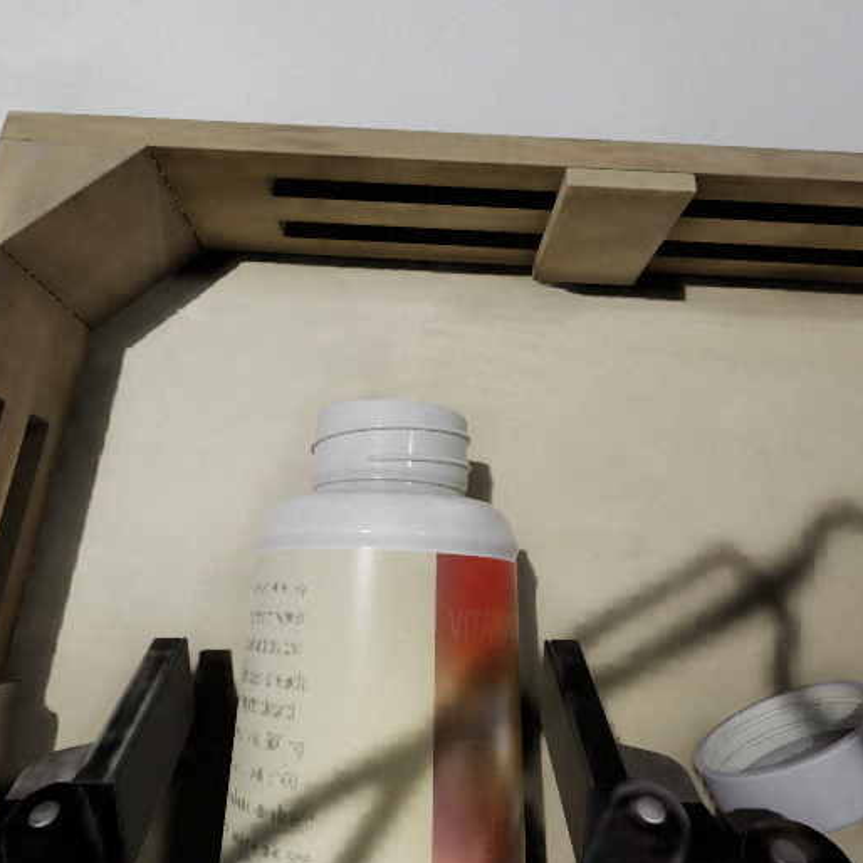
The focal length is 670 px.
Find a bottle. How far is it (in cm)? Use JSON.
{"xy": [417, 571], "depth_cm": 11.7}
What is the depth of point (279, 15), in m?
0.24
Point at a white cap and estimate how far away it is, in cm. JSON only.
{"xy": [825, 776], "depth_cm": 12.0}
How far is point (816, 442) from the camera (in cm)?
18.2
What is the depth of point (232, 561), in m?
0.17
